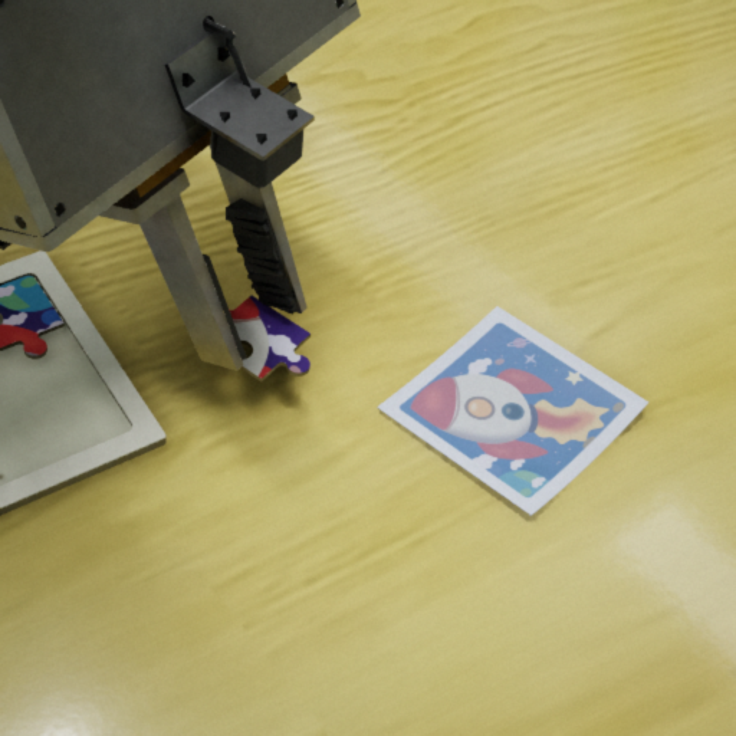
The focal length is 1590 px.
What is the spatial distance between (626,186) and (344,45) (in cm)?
15.5

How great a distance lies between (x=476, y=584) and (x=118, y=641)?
0.426 feet

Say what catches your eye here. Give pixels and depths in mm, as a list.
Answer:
- white puzzle board (78,414): 610 mm
- blue rocket picture card (502,397): 634 mm

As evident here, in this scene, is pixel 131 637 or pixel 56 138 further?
pixel 131 637

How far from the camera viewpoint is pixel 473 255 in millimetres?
684

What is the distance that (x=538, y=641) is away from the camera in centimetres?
56.6

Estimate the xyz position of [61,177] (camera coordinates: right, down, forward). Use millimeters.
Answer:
(-97, -60, 503)

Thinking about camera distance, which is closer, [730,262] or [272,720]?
[272,720]

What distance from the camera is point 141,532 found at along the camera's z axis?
58.2 cm

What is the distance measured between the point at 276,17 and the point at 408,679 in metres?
0.236

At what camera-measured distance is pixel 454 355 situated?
64.6 cm

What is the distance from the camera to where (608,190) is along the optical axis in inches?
28.21

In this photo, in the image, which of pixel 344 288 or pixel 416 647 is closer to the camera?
pixel 416 647

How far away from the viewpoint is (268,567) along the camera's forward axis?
57.7cm

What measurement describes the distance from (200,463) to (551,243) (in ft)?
0.628

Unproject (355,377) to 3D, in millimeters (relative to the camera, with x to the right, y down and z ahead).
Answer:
(-5, 4, 636)

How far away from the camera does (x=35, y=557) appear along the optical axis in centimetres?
57.1

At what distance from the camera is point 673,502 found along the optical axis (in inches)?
23.99
